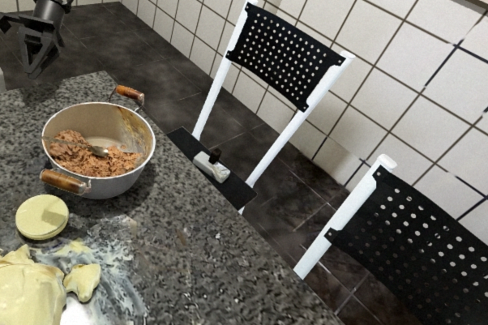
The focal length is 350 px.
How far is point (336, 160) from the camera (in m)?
1.808
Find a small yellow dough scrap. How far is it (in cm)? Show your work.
Pixel: (81, 277)
Edges: (70, 272), (96, 286)
Size in the image = √((96 − 70)² + (286 − 272)²) = 30 px
True size ≈ 4.2 cm
Depth = focal length × true size / size in the image = 350 × 4.2 / 30 = 49.0 cm
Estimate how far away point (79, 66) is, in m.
2.070
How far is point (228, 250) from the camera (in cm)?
59.7
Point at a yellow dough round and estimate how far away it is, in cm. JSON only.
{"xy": [36, 218], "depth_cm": 54.1}
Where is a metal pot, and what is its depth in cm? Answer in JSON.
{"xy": [127, 133], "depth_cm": 69.8}
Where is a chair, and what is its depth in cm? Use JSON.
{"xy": [240, 194], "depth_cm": 110.6}
